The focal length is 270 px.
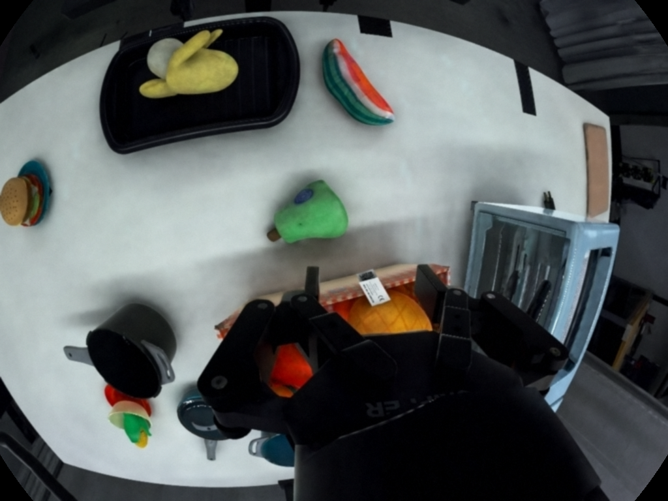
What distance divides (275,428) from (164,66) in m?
0.318

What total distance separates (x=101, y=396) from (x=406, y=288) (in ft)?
1.933

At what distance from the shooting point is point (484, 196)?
1.299 feet

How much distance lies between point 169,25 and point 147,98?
4.42 inches

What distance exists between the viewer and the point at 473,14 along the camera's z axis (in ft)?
3.302

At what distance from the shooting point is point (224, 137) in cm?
28.8

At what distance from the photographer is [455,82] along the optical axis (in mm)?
335

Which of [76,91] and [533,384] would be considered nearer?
[533,384]

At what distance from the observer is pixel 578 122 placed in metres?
0.426

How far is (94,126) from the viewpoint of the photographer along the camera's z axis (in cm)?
23.3

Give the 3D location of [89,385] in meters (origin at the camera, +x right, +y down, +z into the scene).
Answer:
(-0.460, 0.254, 0.310)

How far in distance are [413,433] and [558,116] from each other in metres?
0.696

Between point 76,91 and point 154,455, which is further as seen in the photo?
point 154,455

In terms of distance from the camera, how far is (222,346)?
0.089 meters

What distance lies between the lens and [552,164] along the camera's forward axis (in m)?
0.424

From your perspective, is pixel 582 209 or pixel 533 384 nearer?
pixel 533 384

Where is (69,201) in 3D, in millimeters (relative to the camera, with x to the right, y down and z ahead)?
(-374, -70, 246)
